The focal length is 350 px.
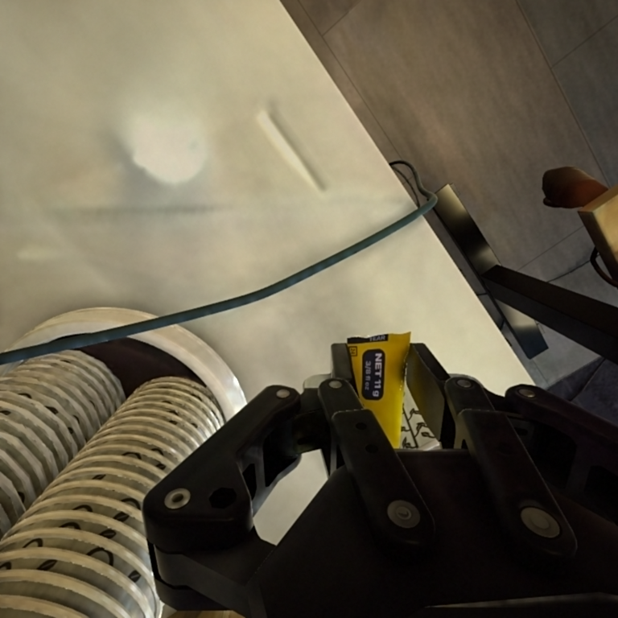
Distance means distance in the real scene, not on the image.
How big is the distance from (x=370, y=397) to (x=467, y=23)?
1.215 metres

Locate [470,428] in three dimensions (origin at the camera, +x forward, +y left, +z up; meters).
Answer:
(0.093, -0.043, -0.032)

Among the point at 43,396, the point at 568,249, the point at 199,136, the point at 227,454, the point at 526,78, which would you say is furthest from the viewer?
the point at 568,249

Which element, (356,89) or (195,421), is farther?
(356,89)

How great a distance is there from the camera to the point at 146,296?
0.305 metres

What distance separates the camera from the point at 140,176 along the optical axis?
10.84 inches

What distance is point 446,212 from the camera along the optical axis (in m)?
0.990

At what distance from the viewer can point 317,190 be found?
27.8cm

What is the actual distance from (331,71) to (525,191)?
2.266ft

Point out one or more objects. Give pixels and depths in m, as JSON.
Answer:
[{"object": "cable", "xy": [7, 360], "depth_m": 0.176}]

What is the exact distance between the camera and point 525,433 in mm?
114

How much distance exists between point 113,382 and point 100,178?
0.542 ft

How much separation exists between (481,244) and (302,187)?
0.888 meters

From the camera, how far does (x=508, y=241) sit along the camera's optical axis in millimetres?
1143

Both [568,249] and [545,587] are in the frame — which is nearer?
[545,587]

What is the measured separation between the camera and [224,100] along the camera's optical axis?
25.9cm

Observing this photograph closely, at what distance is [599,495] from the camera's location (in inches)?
3.96

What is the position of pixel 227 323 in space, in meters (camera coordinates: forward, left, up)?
(0.312, 0.072, -0.013)
